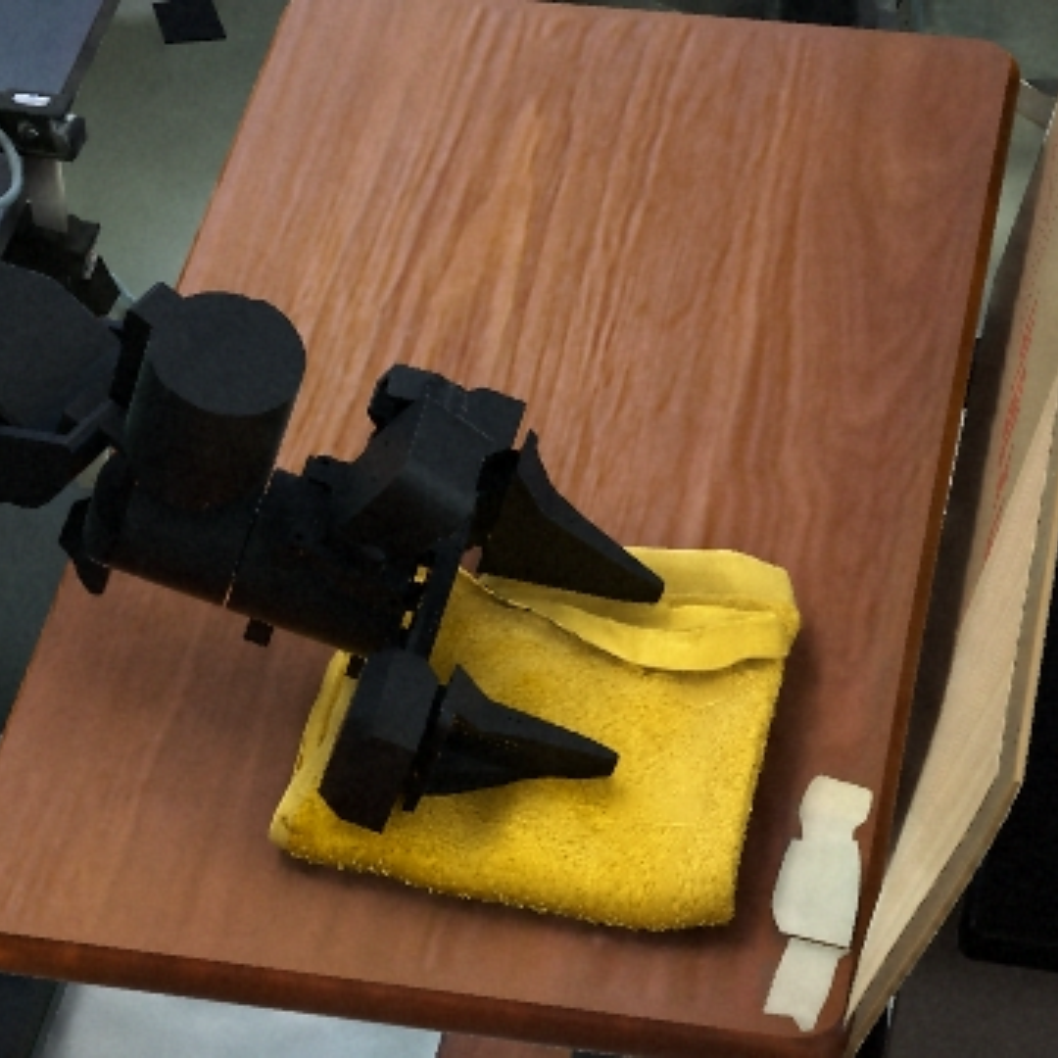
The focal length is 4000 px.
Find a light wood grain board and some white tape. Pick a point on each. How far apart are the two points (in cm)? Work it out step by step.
Light wood grain board: at (930, 815), depth ≈ 140.5 cm
White tape: at (824, 877), depth ≈ 146.3 cm
Offset across the image ≈ 4.0 cm
Depth offset = 146.3 - 140.5 = 5.8 cm
Straight-line distance = √(offset across the image² + depth offset²) = √(4.0² + 5.8²) = 7.0 cm
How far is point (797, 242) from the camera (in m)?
1.731
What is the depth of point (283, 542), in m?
1.471
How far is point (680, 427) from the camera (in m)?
1.650
